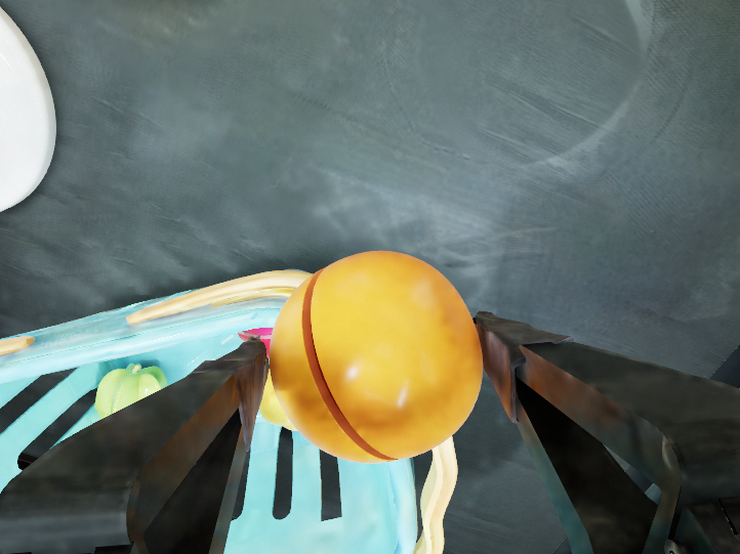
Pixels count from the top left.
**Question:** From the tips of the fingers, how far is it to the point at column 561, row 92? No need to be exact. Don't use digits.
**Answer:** eight inches

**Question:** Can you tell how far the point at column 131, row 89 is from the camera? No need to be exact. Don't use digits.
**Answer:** eleven inches

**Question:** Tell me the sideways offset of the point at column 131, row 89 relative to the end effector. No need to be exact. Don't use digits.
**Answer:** left five inches

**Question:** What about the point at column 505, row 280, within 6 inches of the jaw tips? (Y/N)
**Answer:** N

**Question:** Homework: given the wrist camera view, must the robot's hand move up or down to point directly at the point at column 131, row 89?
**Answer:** up

